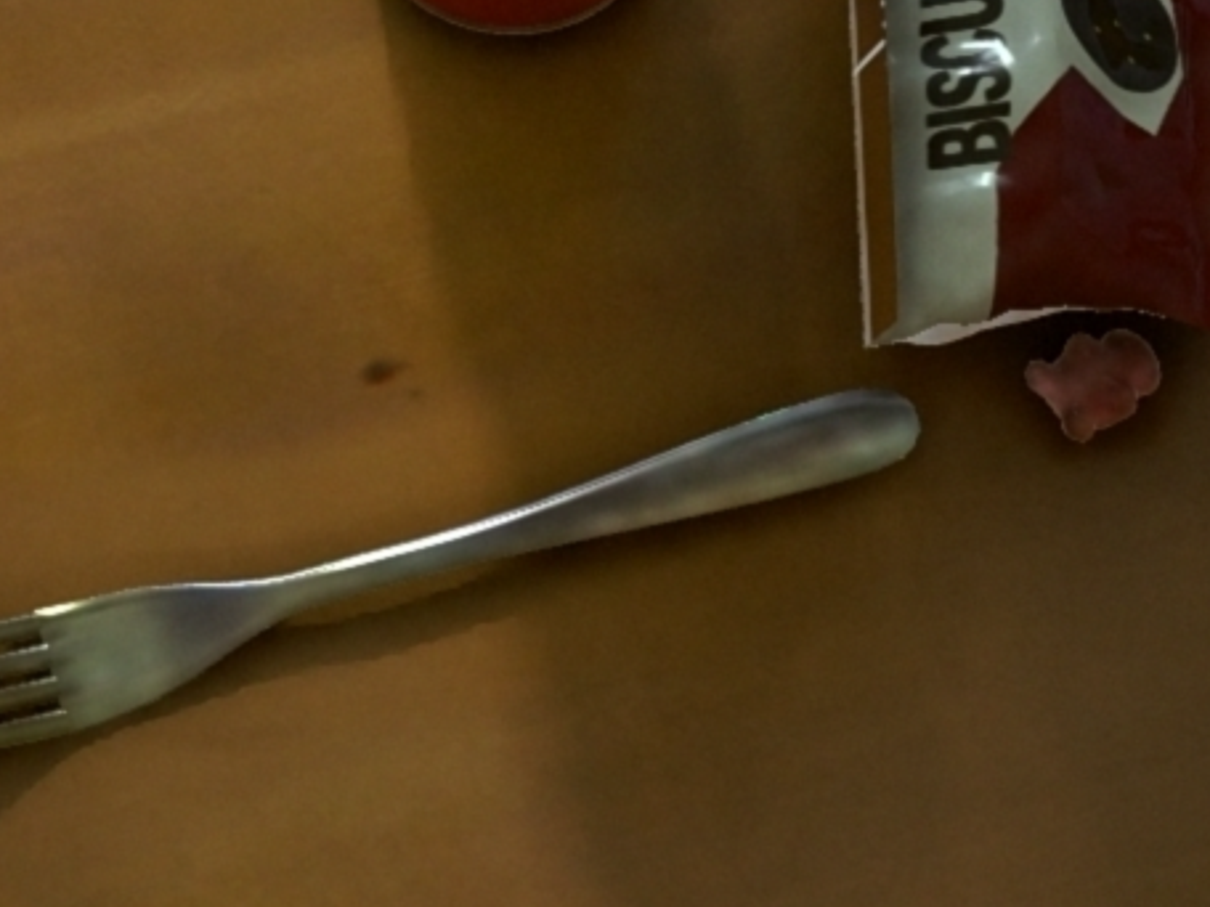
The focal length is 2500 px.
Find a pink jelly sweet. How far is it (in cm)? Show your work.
Location: (1107, 367)
Edges: (1051, 407), (1148, 345)
Apparent size = √((1148 - 1051)² + (407 - 345)²) = 115 px
True size ≈ 1.9 cm
Depth = focal length × true size / apparent size = 2500 × 1.9 / 115 = 41.3 cm
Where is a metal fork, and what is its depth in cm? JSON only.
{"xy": [94, 659], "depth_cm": 39.7}
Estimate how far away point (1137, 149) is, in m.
0.395
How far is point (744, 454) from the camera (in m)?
0.406
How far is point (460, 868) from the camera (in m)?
0.392
